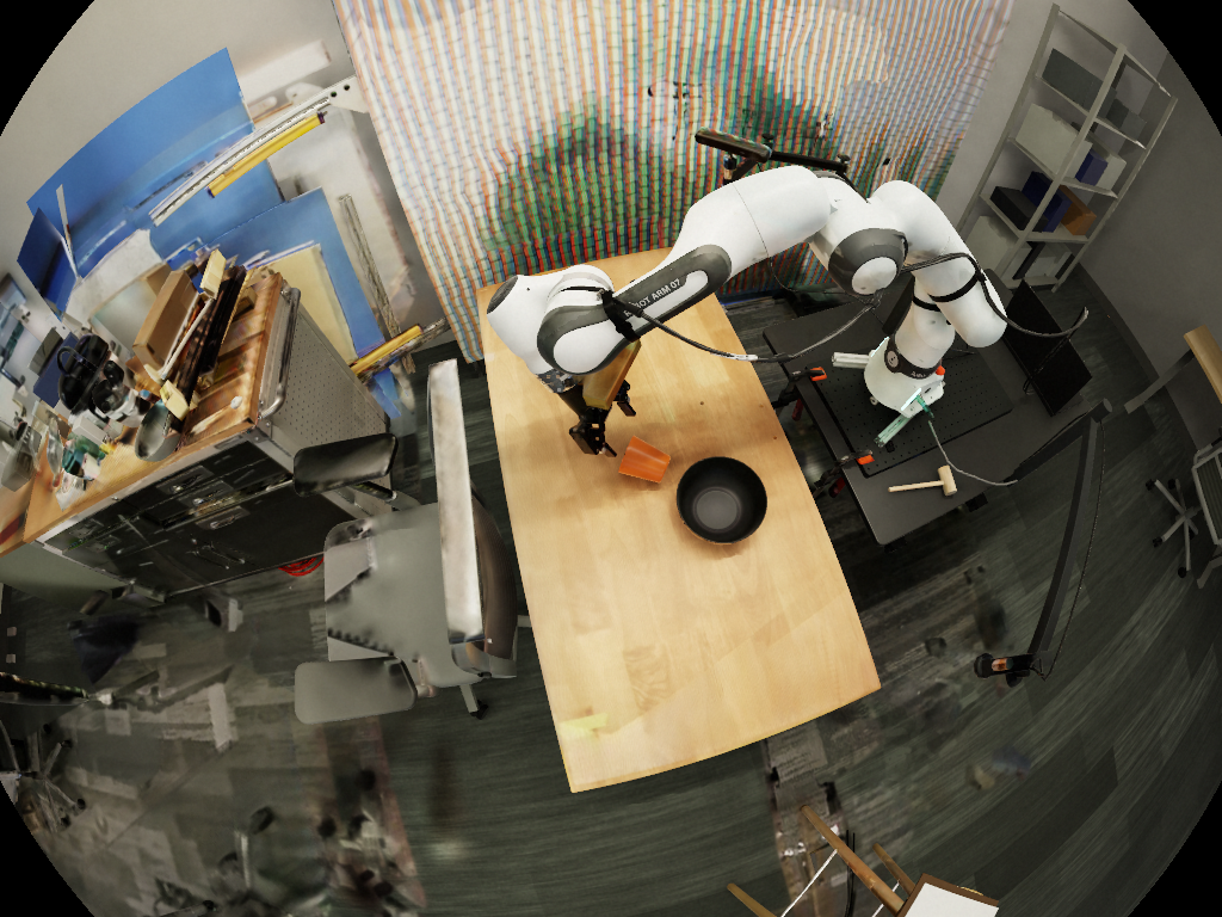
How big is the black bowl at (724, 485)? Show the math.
True size ≈ 17.0 cm
Edges: (676, 500), (767, 500)
Size in the image = 767 - 676 = 91 px
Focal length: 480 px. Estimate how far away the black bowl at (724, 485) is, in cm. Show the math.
Depth = focal length × true size / size in the image = 480 × 17.0 / 91 = 89.7 cm
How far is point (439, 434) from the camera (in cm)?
63.9
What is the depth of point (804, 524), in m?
0.886
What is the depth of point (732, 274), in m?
0.541
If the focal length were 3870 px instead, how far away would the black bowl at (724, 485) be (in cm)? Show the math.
Depth = focal length × true size / size in the image = 3870 × 17.0 / 91 = 723.0 cm
